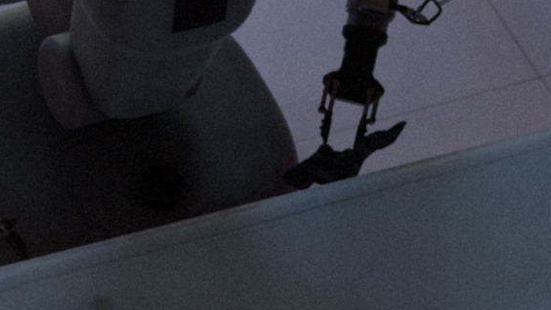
The dark grey cloth seen at column 304, row 173 lies at roughly 3.2 meters from the camera.
The scene depth at the point at column 80, row 296 is 2.9 meters.
The point at column 389, row 184 is at a depth of 3.1 meters.
Looking through the camera, the point at column 499, row 3 is about 4.0 meters away.
In the real scene, the point at column 185, row 284 and the dark grey cloth seen at column 304, row 173 are separated by 0.3 meters, point to point.
From where the picture was taken, the point at column 227, row 241 is about 3.0 meters away.
